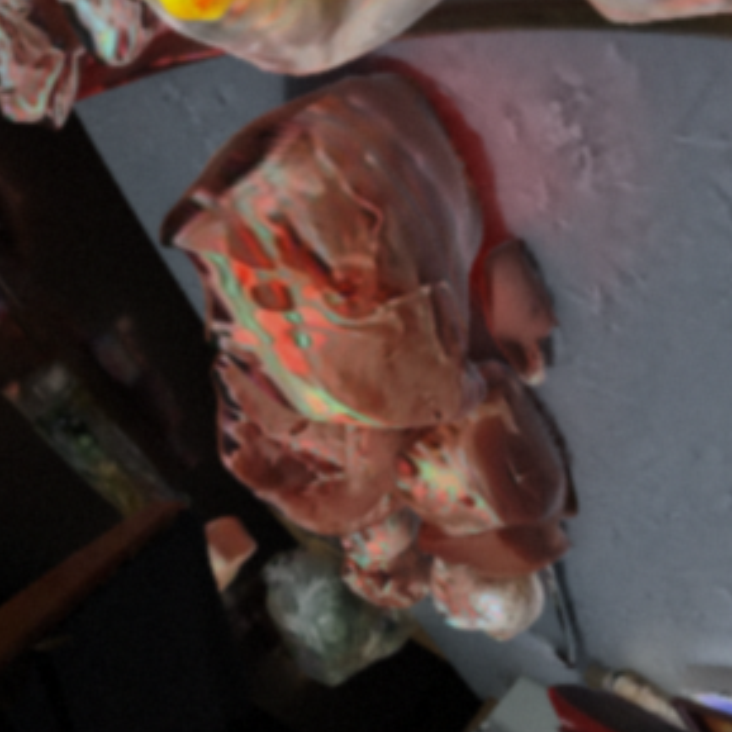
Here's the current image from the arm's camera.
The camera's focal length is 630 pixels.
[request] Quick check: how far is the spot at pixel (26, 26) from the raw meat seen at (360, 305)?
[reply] 39 centimeters.
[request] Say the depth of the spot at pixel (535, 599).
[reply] 59 centimeters.
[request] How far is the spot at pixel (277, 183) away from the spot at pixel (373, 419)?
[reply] 14 centimeters.
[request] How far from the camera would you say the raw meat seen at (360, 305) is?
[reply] 29 centimeters.
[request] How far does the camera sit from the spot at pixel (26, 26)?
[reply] 41 centimeters.
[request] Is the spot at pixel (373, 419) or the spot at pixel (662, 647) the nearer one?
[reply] The spot at pixel (373, 419).
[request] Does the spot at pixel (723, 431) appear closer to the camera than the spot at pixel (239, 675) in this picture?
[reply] No.
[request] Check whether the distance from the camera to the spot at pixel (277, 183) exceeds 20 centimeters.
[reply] Yes.
